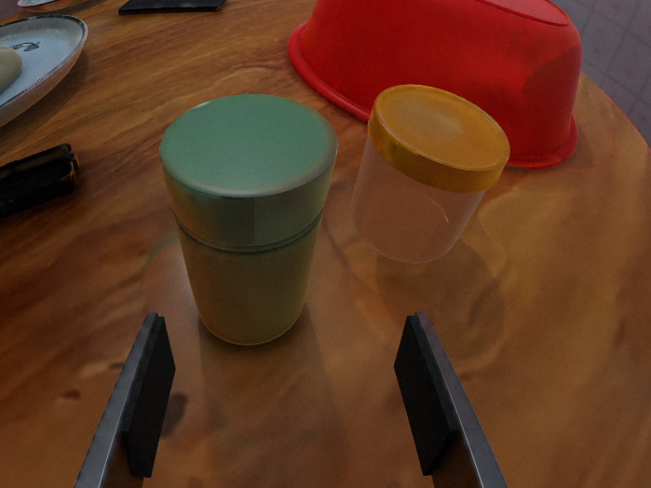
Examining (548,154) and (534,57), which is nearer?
(534,57)

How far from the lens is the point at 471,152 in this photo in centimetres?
20.9

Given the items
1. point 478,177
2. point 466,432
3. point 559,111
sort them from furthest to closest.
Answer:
1. point 559,111
2. point 478,177
3. point 466,432

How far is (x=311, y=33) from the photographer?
16.03 inches

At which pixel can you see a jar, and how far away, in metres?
(415,220), 0.230 metres

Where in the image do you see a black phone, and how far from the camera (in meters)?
(141,1), 0.517 meters

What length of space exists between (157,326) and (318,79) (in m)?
0.33

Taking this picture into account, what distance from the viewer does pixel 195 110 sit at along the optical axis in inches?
5.84

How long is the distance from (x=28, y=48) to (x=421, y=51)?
510 mm

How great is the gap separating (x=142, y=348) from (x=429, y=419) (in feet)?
0.31

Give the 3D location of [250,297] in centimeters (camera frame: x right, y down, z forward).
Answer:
(-3.2, 2.3, 16.9)

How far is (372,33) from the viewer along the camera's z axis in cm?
33.2

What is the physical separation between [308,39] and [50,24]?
384mm

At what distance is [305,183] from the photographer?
0.419 ft

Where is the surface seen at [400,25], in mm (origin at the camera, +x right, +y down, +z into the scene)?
(70, -191, 314)

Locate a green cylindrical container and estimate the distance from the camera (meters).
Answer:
[241,280], 0.158 meters

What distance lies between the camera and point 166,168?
12.5cm

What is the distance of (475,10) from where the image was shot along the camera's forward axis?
288 mm

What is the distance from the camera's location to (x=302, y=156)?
0.14 meters

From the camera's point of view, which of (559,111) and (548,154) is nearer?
(559,111)
